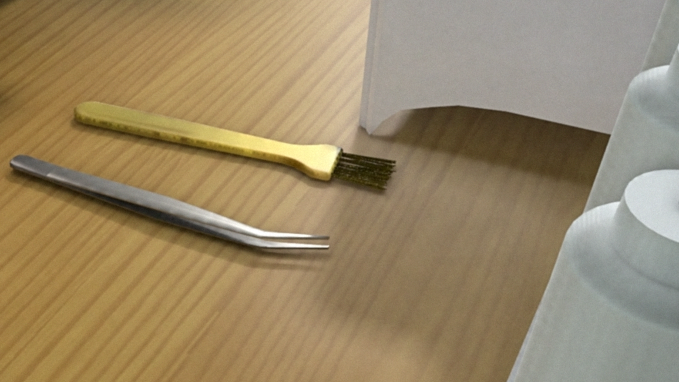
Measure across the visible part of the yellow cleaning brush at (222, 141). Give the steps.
Physical size ≈ 12.1 cm
Edge pixels: (74, 111), (389, 175)
Size in the image = √((389 − 74)² + (175 − 111)²) = 321 px
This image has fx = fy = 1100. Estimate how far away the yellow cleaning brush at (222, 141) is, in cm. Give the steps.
Distance from the camera = focal length × physical size / size in the image = 1100 × 12.1 / 321 = 41.5 cm
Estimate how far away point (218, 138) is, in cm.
40.4
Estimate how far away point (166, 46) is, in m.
0.473
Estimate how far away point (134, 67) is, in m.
0.455
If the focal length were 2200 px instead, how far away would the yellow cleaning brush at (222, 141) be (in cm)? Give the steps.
Distance from the camera = focal length × physical size / size in the image = 2200 × 12.1 / 321 = 82.9 cm
